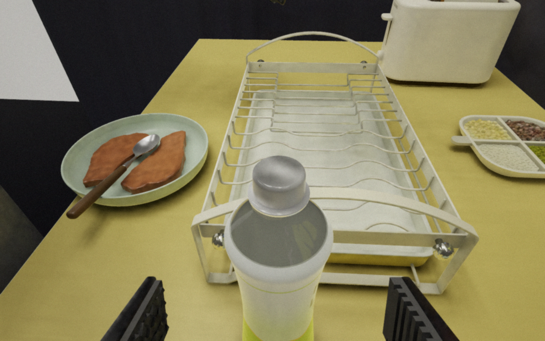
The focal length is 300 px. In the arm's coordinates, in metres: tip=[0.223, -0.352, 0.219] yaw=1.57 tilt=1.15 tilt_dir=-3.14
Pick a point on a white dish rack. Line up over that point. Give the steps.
White dish rack: at (466, 238)
Going straight down, the gripper lands: below the image
Gap right in the image ≈ 0.166 m
Gap up in the image ≈ 0.110 m
Image right, in the arm's axes = (cos(yaw), sin(yaw)) = (cos(1.57), sin(1.57)) = (0.001, 1.000)
Image up, in the arm's axes = (-sin(yaw), cos(yaw)) = (-1.000, 0.001)
Move = gap right × image right + gap up × image up = 0.166 × (0.001, 1.000) + 0.110 × (-1.000, 0.001) = (-0.110, 0.166) m
New position = tip + move = (0.223, -0.352) + (-0.110, 0.166) = (0.113, -0.186) m
Distance to move = √((-0.110)² + 0.166²) = 0.199 m
Lined up before moving (within 0.02 m)? 0.199 ≥ 0.02, so no
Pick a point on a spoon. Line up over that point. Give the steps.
Spoon: at (94, 194)
Going straight down, the gripper lands: below the image
Gap right in the image ≈ -0.214 m
Gap up in the image ≈ 0.203 m
Image right, in the arm's axes = (cos(yaw), sin(yaw)) = (cos(1.57), sin(1.57)) = (0.001, 1.000)
Image up, in the arm's axes = (-sin(yaw), cos(yaw)) = (-1.000, 0.001)
Move = gap right × image right + gap up × image up = -0.214 × (0.001, 1.000) + 0.203 × (-1.000, 0.001) = (-0.203, -0.214) m
New position = tip + move = (0.223, -0.352) + (-0.203, -0.214) = (0.020, -0.566) m
Distance to move = √((-0.203)² + (-0.214)²) = 0.295 m
Lined up before moving (within 0.02 m)? 0.295 ≥ 0.02, so no
